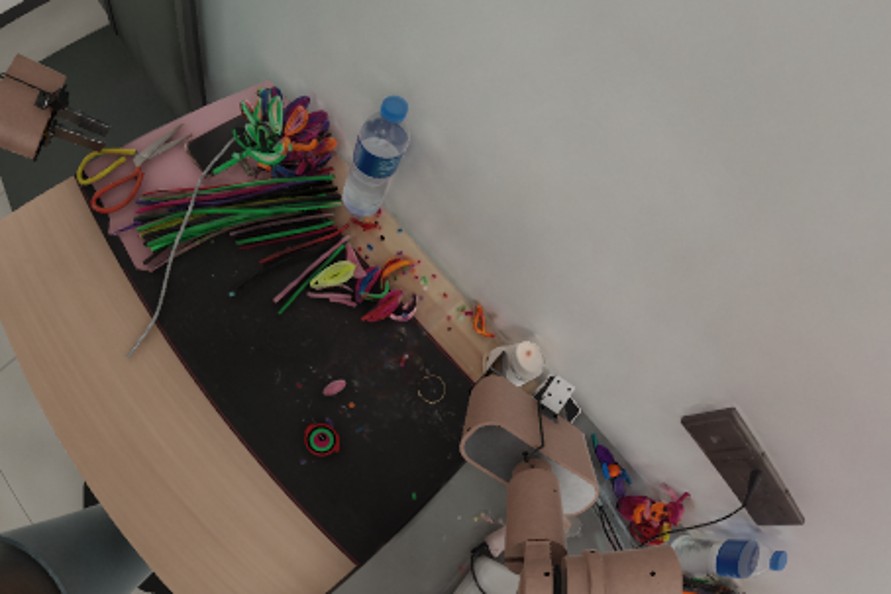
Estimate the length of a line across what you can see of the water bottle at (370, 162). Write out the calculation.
Real span ≈ 5.7 cm
Edge pixels: (353, 157), (396, 171)
Apparent span = √((396 − 353)² + (171 − 157)²) = 45 px
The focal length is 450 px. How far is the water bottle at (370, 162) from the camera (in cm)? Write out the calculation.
Depth = focal length × real span ÷ apparent span = 450 × 5.7 ÷ 45 = 57.0 cm
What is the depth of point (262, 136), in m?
0.599
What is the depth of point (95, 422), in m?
0.456
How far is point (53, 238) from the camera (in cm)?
53.4
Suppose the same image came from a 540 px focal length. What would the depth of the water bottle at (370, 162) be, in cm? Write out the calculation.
Depth = focal length × real span ÷ apparent span = 540 × 5.7 ÷ 45 = 68.4 cm
